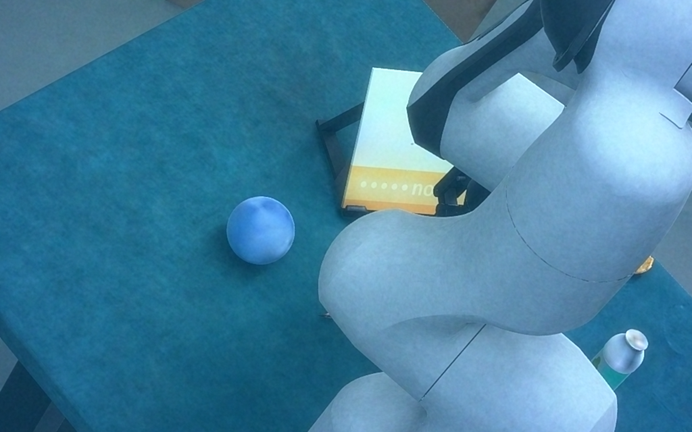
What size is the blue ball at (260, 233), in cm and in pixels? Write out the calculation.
True size ≈ 6.5 cm
Edge pixels: (260, 196), (260, 264)
Size in the image = 264 - 196 = 68 px
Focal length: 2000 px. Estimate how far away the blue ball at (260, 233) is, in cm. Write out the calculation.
Depth = focal length * true size / size in the image = 2000 * 6.5 / 68 = 191.2 cm
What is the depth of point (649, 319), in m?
2.147
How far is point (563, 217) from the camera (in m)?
1.295
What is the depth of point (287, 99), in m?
2.112
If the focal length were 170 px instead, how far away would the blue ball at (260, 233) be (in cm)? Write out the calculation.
Depth = focal length * true size / size in the image = 170 * 6.5 / 68 = 16.2 cm
